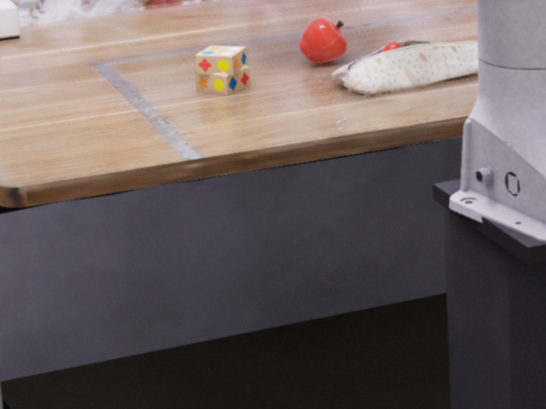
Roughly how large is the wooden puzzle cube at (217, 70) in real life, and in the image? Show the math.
Actual size ≈ 6.6 cm
Edge pixels: (196, 70), (249, 70)
Apparent size = 249 - 196 = 53 px
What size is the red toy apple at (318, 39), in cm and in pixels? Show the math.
Actual size ≈ 5.8 cm
Edge pixels: (298, 44), (343, 35)
Apparent size = √((343 - 298)² + (44 - 35)²) = 46 px
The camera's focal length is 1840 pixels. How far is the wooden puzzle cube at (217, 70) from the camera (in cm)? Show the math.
Depth = focal length · actual size / apparent size = 1840 · 6.6 / 53 = 229.1 cm
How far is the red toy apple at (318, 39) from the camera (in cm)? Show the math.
Depth = focal length · actual size / apparent size = 1840 · 5.8 / 46 = 232.0 cm
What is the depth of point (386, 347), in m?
3.618
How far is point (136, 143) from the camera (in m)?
2.069
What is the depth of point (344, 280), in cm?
378.3
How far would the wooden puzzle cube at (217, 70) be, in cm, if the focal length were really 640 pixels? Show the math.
Depth = focal length · actual size / apparent size = 640 · 6.6 / 53 = 79.7 cm
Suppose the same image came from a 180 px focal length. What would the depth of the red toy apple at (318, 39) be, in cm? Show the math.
Depth = focal length · actual size / apparent size = 180 · 5.8 / 46 = 22.7 cm
